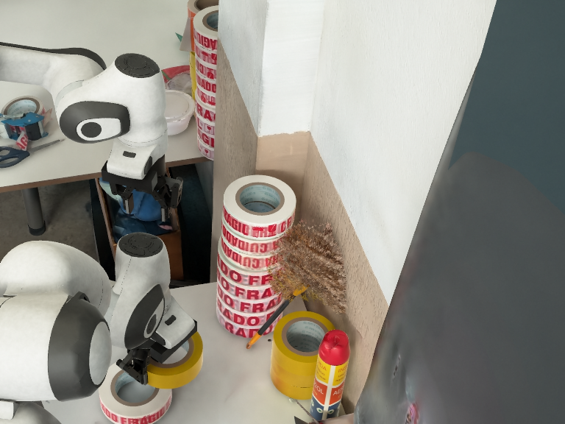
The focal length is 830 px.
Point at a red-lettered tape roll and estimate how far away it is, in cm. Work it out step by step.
Position in the image: (246, 294)
Endpoints: (217, 274), (269, 297)
Apparent span = √((269 − 217)² + (297 − 274)²) = 57 px
Physical span ≈ 11.8 cm
Depth = focal length × physical span ÷ apparent span = 830 × 11.8 ÷ 57 = 171.8 cm
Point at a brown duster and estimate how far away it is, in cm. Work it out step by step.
Position in the image: (311, 263)
Endpoints: (268, 281), (347, 300)
Apparent span = √((347 − 268)² + (300 − 281)²) = 81 px
Physical span ≈ 15.6 cm
Depth = focal length × physical span ÷ apparent span = 830 × 15.6 ÷ 81 = 159.9 cm
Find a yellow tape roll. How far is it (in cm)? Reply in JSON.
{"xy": [288, 355], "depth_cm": 160.2}
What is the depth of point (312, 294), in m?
1.65
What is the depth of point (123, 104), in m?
1.33
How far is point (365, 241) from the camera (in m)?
1.42
